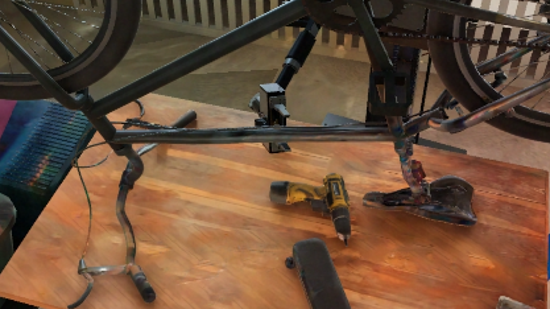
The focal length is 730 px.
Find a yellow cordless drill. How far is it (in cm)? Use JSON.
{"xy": [289, 193], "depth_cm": 179.2}
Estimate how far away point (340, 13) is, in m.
1.780
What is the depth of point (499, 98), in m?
1.470
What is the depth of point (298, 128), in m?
1.616
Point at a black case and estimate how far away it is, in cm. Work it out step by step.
Location: (309, 268)
Edge pixels: (303, 292), (338, 278)
Apparent span = √((338 − 303)² + (292 − 278)²) = 38 px
True span ≈ 8.4 cm
Distance from the camera = focal length × true span / apparent span = 730 × 8.4 / 38 = 161.4 cm
